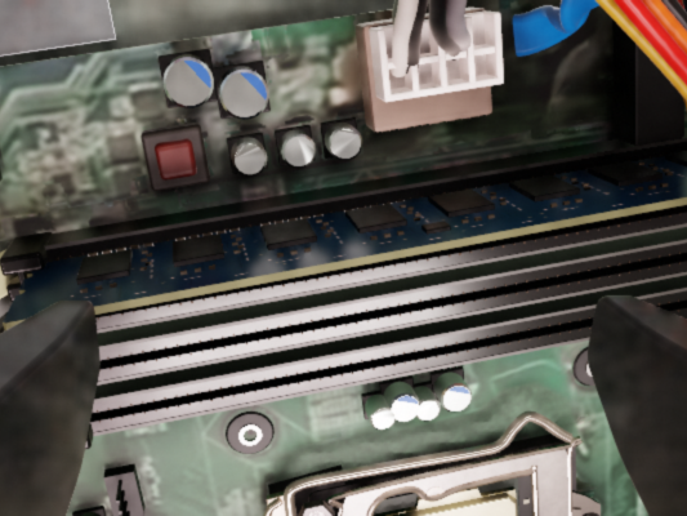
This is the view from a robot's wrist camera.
[request] distance from camera to the spot at (x=334, y=317) (centimetres)?
[reply] 15.6 cm
[request] Say the depth of the spot at (x=480, y=209). Measure in centimetres.
[reply] 13.5 cm
[request] Give me the depth of the installed ram module near (x=590, y=200). Measure in centimetres.
[reply] 13.4 cm
[request] Is it more than 30 cm from the camera to the spot at (x=583, y=47)?
[reply] nope
